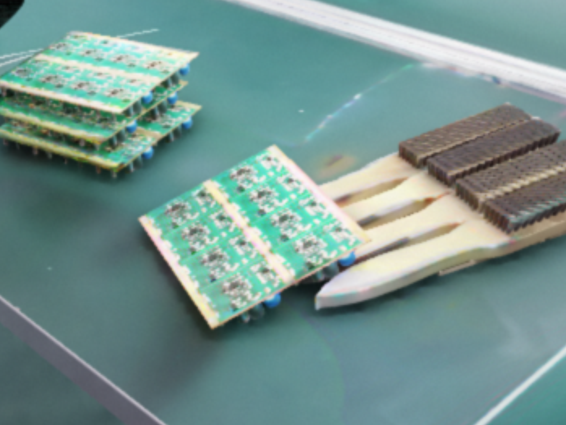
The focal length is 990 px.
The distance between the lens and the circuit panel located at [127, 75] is 70.7 centimetres.
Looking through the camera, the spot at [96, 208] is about 64.3 centimetres away.
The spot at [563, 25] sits 82.1 centimetres from the camera.
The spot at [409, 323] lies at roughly 53.2 centimetres from the camera.
